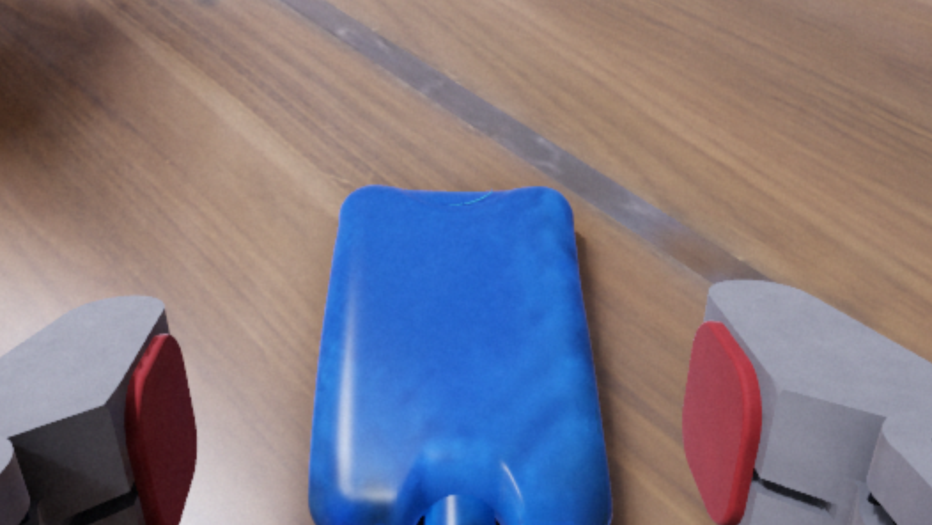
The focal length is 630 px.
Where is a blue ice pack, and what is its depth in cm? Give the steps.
Pixel: (443, 298)
Edges: (315, 381), (596, 381)
Span in pixels = 596 - 315 = 281 px
Physical span ≈ 8.6 cm
Depth = focal length × physical span / span in pixels = 630 × 8.6 / 281 = 19.3 cm
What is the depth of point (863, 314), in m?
0.23
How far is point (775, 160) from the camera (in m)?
0.28
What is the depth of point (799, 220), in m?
0.26
